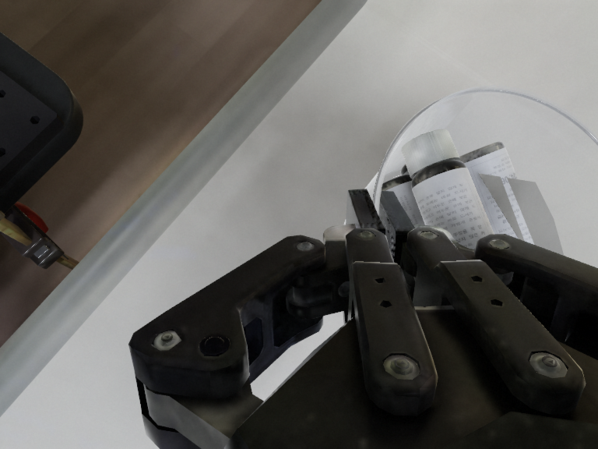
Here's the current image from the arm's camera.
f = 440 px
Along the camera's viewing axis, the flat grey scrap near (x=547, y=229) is 0.198 meters out.
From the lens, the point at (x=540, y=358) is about 0.076 meters away.
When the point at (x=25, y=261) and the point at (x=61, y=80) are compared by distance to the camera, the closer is the point at (x=61, y=80).
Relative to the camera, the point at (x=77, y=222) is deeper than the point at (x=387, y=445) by 0.946 meters.
